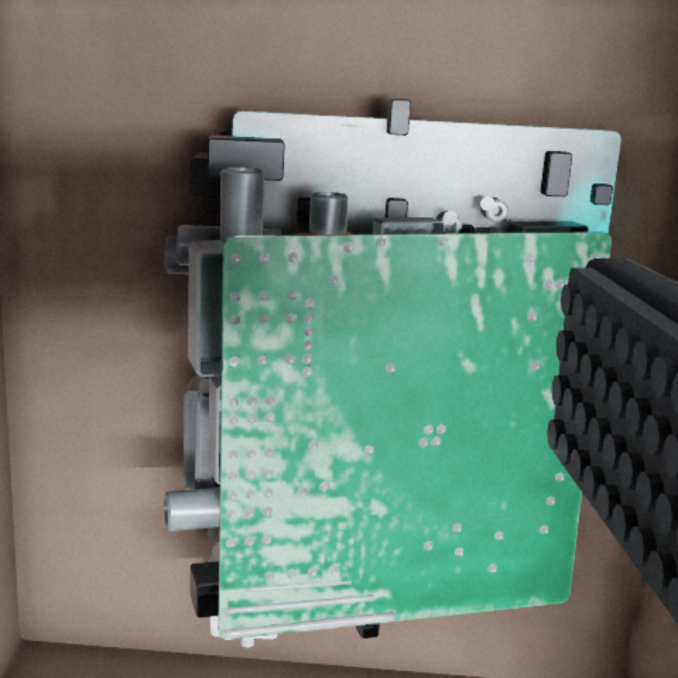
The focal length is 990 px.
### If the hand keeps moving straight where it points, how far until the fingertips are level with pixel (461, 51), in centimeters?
About 13.0 centimeters.

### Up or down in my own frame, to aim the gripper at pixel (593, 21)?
To aim directly at pixel (593, 21), the end effector must shift, in its own frame, up.

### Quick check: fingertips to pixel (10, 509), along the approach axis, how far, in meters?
0.145 meters.

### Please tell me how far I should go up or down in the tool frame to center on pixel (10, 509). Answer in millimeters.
The up/down offset of pixel (10, 509) from the tool axis, in the gripper's frame, is 91 millimeters down.

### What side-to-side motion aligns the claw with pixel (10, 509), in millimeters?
Around 70 millimeters to the left.

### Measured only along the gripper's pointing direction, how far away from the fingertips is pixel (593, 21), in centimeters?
12.7 centimeters from the fingertips.

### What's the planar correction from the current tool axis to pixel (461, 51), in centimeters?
Shift 4.6 centimeters to the right and 3.1 centimeters up.

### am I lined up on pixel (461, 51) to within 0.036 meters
No.

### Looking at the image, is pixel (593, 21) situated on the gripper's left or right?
Right for pixel (593, 21).

